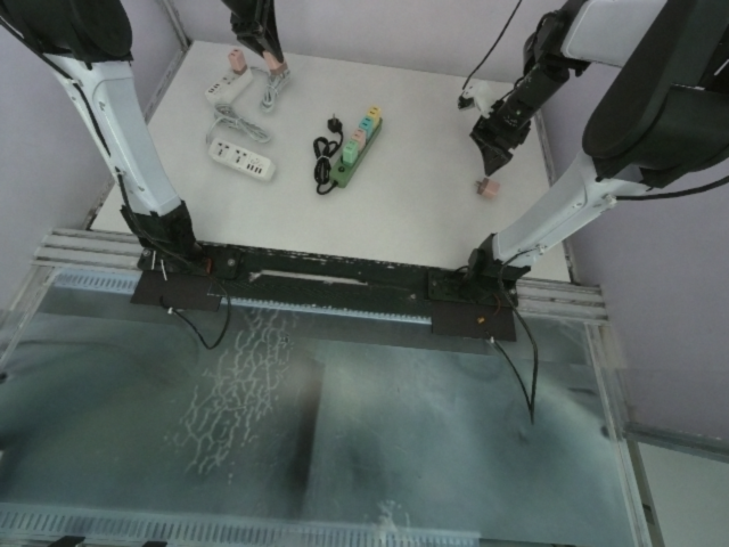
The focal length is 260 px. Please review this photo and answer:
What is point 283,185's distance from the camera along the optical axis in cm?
64.6

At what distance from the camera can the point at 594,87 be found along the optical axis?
0.685 m

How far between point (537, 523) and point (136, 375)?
2.469 feet

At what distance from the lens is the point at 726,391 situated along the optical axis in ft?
1.284

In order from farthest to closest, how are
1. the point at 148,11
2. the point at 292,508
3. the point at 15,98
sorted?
the point at 148,11
the point at 15,98
the point at 292,508

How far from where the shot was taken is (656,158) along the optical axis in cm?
23.0

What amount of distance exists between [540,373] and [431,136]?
666 mm

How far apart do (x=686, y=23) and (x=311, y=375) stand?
591 mm

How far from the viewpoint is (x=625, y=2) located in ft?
0.886

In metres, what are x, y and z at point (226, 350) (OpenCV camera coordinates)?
(-0.269, 0.149, 0.496)

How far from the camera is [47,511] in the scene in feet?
1.299

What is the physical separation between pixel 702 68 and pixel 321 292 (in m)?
0.532

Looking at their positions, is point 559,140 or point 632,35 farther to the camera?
point 559,140

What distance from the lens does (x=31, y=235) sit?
53.2 centimetres

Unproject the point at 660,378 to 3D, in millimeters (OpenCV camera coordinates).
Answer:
(550, 196, 475)

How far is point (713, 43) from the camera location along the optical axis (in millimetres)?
189

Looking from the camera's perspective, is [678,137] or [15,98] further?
[15,98]
